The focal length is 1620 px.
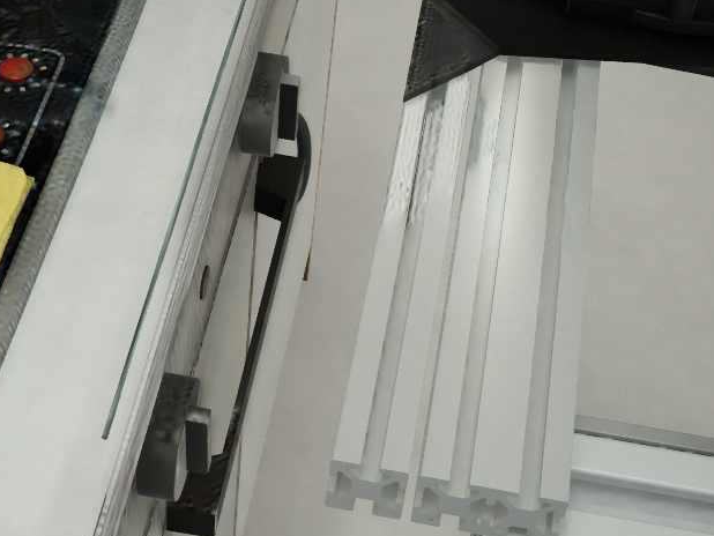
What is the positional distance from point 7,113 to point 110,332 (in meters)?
0.104

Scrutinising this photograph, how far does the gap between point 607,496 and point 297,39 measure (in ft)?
1.454

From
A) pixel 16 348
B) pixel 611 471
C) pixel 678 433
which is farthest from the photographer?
pixel 678 433

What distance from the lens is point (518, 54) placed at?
20.51 inches

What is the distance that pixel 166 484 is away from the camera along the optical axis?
1.729 ft

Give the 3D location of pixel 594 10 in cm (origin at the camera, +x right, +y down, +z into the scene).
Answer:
(7.7, -8.4, 53.0)

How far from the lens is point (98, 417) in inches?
18.66

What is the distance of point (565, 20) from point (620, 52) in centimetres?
2.2

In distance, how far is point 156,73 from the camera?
1.921 ft

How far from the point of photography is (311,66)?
37.47 inches

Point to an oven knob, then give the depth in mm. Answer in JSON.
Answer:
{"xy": [268, 110], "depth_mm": 647}

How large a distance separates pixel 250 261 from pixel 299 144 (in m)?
0.061

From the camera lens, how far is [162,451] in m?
0.522

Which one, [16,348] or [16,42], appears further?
[16,42]

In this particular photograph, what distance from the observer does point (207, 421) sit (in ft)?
1.732

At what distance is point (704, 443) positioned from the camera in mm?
1127

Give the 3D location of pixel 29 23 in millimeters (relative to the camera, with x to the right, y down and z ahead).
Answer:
(-120, -89, 592)

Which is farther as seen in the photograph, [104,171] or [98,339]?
[104,171]
